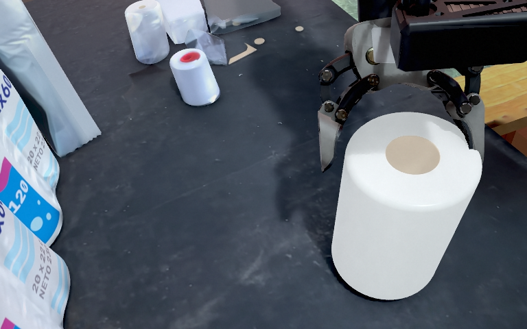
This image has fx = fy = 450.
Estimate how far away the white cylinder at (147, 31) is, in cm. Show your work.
Physical size ≈ 5.8 cm
Edge pixels: (130, 35), (165, 28)
Apparent size = √((165 - 130)² + (35 - 28)²) = 36 px
Depth = focal length · physical size / apparent size = 450 · 5.8 / 36 = 72.5 cm
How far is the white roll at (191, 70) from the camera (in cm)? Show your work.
Physical size ≈ 8.7 cm
Edge pixels: (183, 49), (205, 104)
Apparent size = √((205 - 183)² + (104 - 49)²) = 59 px
Depth = focal length · physical size / apparent size = 450 · 8.7 / 59 = 66.4 cm
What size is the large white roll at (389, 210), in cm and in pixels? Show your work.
Physical size ≈ 17.0 cm
Edge pixels: (352, 287), (436, 116)
Apparent size = √((436 - 352)² + (287 - 116)²) = 191 px
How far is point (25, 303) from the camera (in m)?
0.37
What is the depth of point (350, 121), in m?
0.60
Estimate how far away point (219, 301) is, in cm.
44.4
